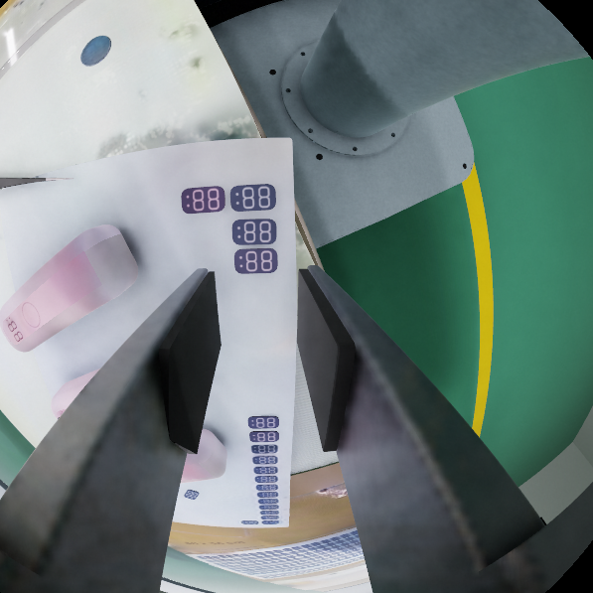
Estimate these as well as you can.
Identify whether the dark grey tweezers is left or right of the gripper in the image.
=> Left
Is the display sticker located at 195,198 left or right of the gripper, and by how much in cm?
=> 2.5cm left
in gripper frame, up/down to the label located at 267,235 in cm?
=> 2.2cm up
